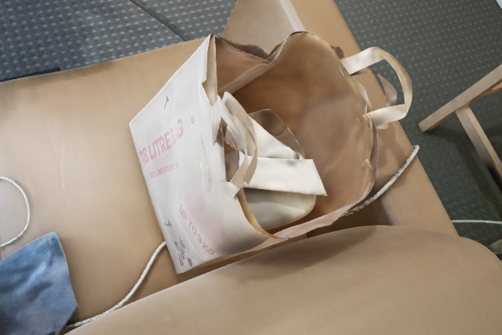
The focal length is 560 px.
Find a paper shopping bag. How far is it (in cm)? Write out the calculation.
Pixel: (298, 71)
Opposite edges: (142, 169), (412, 87)
Span in the image = √((412 − 142)² + (169 − 87)²) = 282 px
True span ≈ 46.4 cm
Depth = focal length × true span ÷ span in the image = 560 × 46.4 ÷ 282 = 92.1 cm
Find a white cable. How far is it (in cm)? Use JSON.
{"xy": [149, 263], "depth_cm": 98.9}
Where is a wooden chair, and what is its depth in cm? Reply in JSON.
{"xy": [468, 123], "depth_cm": 170.3}
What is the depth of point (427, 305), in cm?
66.2
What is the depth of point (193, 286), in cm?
80.8
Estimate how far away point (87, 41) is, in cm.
169.7
